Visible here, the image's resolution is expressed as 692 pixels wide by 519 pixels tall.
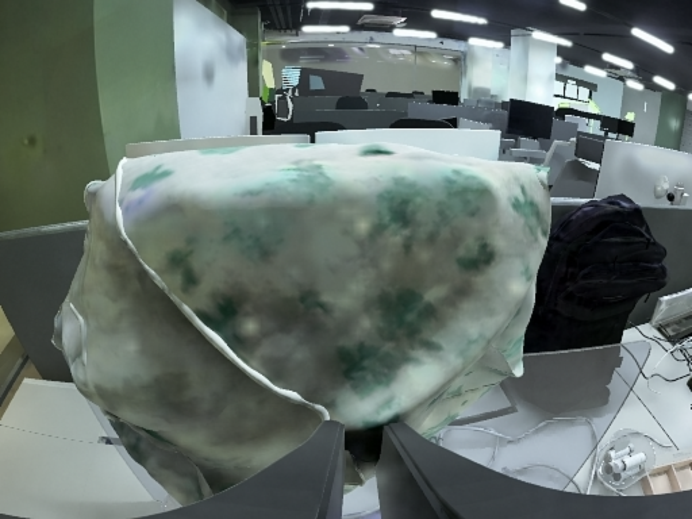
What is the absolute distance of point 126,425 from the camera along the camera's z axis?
76mm

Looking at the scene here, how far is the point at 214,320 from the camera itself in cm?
7.1

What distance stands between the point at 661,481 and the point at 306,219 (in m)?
0.897

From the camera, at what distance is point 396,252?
0.076 meters

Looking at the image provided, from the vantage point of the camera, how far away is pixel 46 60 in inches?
36.46

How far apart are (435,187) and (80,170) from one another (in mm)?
1638

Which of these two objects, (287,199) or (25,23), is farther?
(25,23)

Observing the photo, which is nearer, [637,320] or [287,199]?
[287,199]

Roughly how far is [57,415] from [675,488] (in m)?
1.384

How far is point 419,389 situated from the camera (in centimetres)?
7.5

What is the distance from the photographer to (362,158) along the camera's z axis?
0.075 m

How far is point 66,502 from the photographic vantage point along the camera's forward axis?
415 mm

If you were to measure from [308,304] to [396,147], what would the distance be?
0.042 metres

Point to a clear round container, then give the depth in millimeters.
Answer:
[625,480], 427 millimeters

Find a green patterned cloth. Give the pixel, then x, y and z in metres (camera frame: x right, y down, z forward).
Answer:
[380,253], at (0.007, -0.001, 0.076)

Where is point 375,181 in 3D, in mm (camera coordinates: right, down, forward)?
(6, -16, 72)

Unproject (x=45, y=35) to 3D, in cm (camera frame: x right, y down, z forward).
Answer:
(-123.6, -91.9, 87.3)

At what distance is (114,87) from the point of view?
3.850 ft

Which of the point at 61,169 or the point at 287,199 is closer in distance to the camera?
the point at 287,199
